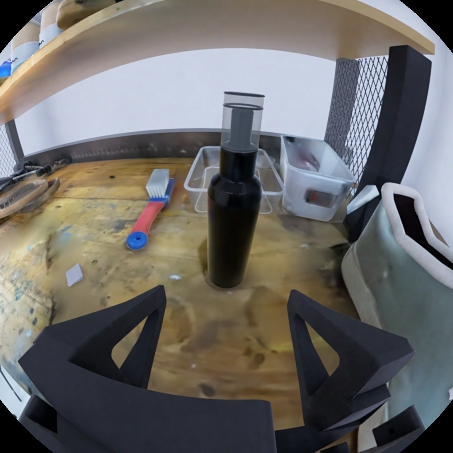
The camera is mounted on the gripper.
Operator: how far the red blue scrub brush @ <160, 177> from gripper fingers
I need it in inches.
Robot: 8.7 inches from the fingertips.
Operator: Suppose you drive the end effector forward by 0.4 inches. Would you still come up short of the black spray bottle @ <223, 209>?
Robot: Yes.
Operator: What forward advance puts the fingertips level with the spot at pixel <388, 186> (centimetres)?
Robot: 4.3 centimetres or so.
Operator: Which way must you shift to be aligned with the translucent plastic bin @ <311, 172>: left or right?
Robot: Pretty sure it's right.
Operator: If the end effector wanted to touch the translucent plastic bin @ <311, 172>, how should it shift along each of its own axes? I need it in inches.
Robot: The gripper should go 3.6 inches to the right, 2.6 inches up and 4.7 inches forward.
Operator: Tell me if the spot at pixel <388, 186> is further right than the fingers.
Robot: Yes.
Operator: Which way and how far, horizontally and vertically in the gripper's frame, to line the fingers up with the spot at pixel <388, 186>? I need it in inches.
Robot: Aligning the claw with the spot at pixel <388, 186> in the end effector's frame takes 5.4 inches to the right and 2.6 inches up.
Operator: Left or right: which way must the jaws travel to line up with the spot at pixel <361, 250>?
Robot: From what I can see, right.
